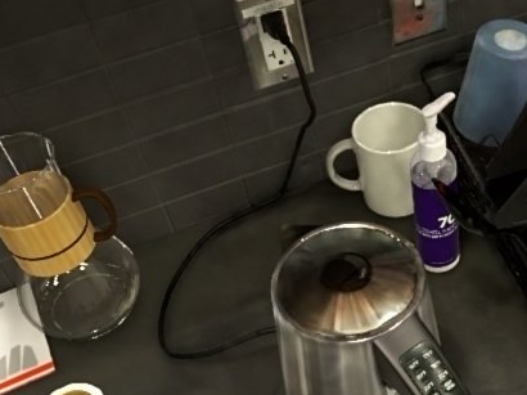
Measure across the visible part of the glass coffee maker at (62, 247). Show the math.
Physical size ≈ 22.6 cm
Edges: (13, 132), (100, 335)
Size in pixels = √((100 − 13)² + (335 − 132)²) = 221 px
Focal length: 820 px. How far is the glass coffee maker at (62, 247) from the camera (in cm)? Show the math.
Depth = focal length × physical size / size in pixels = 820 × 22.6 / 221 = 83.9 cm
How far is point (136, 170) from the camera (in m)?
0.911
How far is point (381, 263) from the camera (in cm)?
60.9
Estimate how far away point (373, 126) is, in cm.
96.1
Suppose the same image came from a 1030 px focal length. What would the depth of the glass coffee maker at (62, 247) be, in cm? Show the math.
Depth = focal length × physical size / size in pixels = 1030 × 22.6 / 221 = 105.3 cm
